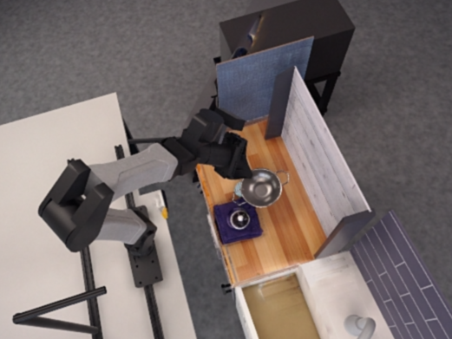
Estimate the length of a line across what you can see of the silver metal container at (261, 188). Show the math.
Physical size ≈ 9.6 cm
Edges: (258, 207), (262, 168)
Size in pixels = √((262 - 258)² + (207 - 168)²) = 39 px
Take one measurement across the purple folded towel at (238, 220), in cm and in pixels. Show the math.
Physical size ≈ 10.8 cm
Edges: (216, 226), (257, 215)
Size in pixels = √((257 - 216)² + (226 - 215)²) = 42 px
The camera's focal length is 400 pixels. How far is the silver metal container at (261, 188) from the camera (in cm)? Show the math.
Distance = focal length · physical size / size in pixels = 400 · 9.6 / 39 = 98.5 cm
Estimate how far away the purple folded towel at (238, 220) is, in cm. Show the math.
Distance = focal length · physical size / size in pixels = 400 · 10.8 / 42 = 102.9 cm
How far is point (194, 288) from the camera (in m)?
1.463
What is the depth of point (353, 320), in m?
0.847
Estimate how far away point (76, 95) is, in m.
1.919
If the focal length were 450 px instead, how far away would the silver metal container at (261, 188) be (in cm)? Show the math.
Distance = focal length · physical size / size in pixels = 450 · 9.6 / 39 = 110.8 cm
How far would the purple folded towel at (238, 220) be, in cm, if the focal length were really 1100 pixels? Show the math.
Distance = focal length · physical size / size in pixels = 1100 · 10.8 / 42 = 282.9 cm
